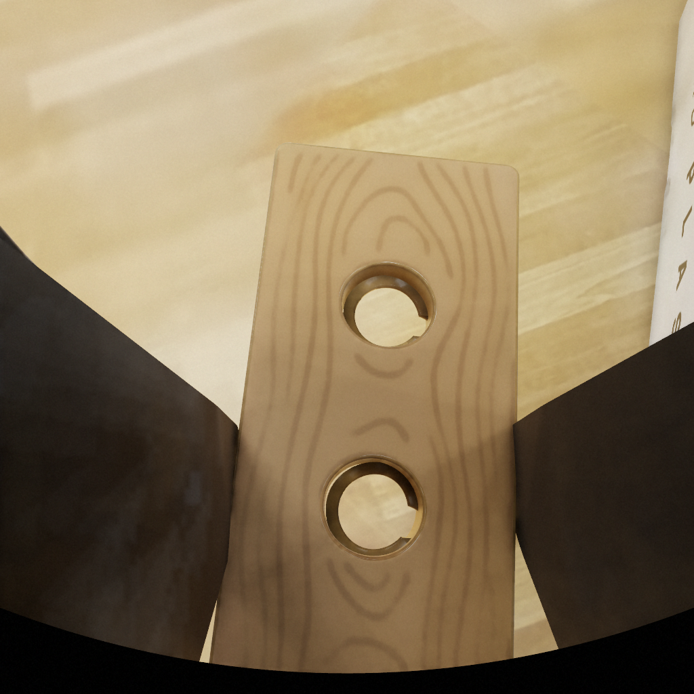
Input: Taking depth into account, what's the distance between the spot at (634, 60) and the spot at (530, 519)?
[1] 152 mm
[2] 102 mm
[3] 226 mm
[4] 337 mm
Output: 4
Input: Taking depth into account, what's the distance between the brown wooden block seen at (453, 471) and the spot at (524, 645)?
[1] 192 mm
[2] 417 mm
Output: 1
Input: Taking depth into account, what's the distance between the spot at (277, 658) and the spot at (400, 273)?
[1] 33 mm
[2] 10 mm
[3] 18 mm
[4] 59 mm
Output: 4
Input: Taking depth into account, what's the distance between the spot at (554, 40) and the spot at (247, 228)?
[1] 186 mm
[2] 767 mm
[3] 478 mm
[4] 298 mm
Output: 1
